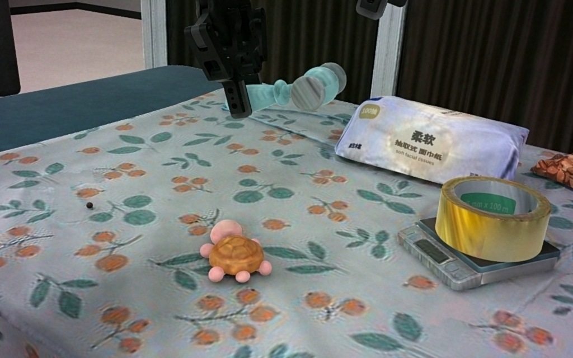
> Compute the depth of the toy turtle at (230, 253) in camera coordinates. (in inches)
roughly 20.0 inches
> what depth is point (381, 229) at
(in inches)
roughly 24.0 inches
> Which lies at a shorter distance from the camera: the silver scale at (439, 256) or point (527, 33)?
the silver scale at (439, 256)
